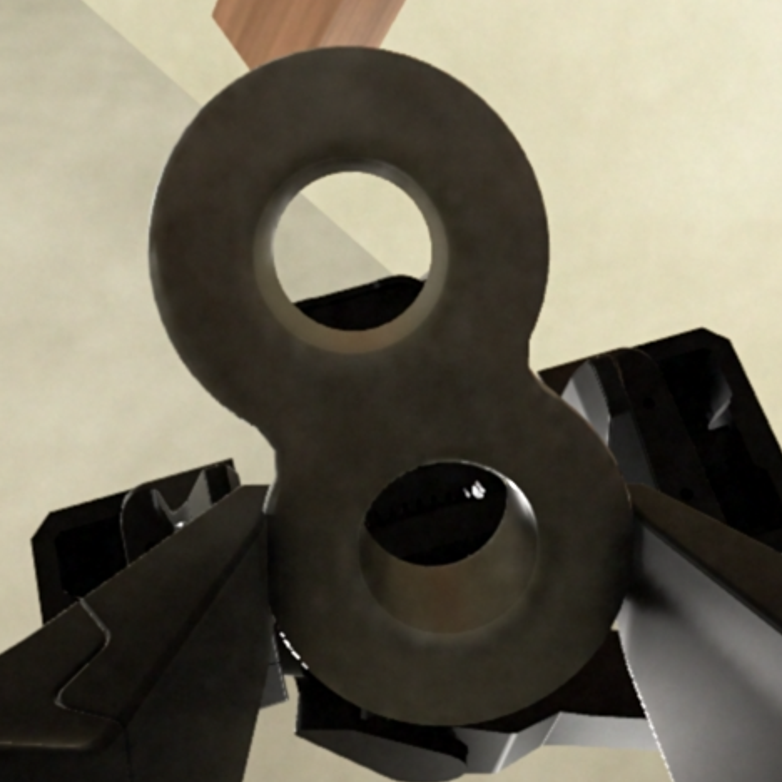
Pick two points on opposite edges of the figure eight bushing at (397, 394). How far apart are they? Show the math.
Real size ≈ 7.4 cm
Endpoints: (284, 55), (504, 715)
Apparent size = √((504 − 284)² + (715 − 55)²) = 696 px
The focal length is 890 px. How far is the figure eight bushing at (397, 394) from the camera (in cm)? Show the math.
Distance = focal length × real size ÷ apparent size = 890 × 7.4 ÷ 696 = 9.5 cm
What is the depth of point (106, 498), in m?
0.22
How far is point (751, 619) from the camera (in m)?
0.07
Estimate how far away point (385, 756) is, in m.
0.34
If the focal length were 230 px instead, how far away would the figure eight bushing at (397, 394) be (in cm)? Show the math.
Distance = focal length × real size ÷ apparent size = 230 × 7.4 ÷ 696 = 2.4 cm
